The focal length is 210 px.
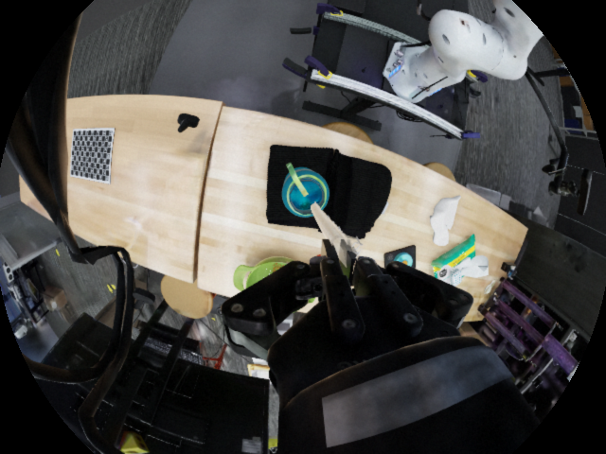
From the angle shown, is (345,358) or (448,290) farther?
(448,290)

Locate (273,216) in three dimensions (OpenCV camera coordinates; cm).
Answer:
(-8.0, -2.9, 56.8)

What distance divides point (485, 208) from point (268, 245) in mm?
849

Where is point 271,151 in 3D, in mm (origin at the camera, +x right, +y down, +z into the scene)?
(-84, -198, 532)

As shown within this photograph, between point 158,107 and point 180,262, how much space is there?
512mm

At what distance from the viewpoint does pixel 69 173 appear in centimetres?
48.0

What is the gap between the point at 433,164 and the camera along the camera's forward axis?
2.906ft

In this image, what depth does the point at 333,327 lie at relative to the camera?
70mm

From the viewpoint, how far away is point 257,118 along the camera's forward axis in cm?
51.3

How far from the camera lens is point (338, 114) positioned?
1.34m

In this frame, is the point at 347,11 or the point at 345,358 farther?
the point at 347,11

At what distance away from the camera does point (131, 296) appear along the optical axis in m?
0.08

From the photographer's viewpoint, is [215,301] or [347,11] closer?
[347,11]

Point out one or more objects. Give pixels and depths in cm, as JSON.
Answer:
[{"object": "blue water bottle", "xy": [296, 190], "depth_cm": 45.6}, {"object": "crumpled white wipe", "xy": [438, 224], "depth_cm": 60.2}, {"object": "clear plastic tube", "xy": [324, 224], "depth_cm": 20.7}, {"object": "calibration board", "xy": [85, 158], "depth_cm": 47.3}]

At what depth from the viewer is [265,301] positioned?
8.8 cm

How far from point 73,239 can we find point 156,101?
678 mm

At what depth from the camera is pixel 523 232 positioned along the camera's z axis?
69.2cm

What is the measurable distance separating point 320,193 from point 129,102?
2.269ft
